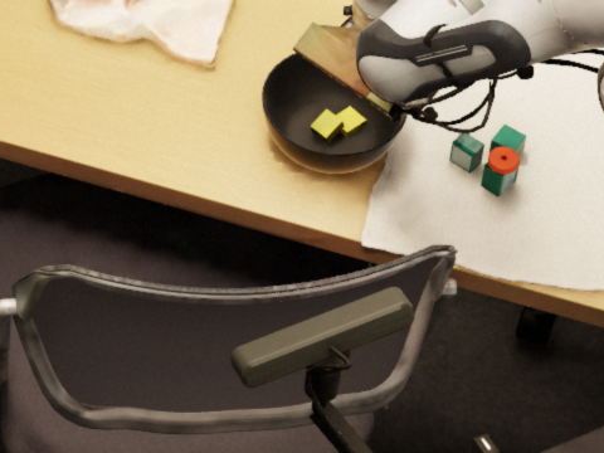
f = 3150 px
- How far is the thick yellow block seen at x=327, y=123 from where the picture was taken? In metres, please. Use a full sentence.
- The thick yellow block seen at x=327, y=123 is at a depth of 3.71m.
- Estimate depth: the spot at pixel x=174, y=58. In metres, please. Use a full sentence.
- The spot at pixel x=174, y=58 has a depth from the camera of 3.79m.
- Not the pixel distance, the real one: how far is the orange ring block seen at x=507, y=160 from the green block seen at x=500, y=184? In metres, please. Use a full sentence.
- Taking depth into account, the orange ring block seen at x=507, y=160 and the green block seen at x=500, y=184 are 0.03m apart.
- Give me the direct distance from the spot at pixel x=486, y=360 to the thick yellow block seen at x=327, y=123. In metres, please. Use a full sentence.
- In the real scene, the spot at pixel x=486, y=360 and the thick yellow block seen at x=327, y=123 are separated by 1.17m, point to point.
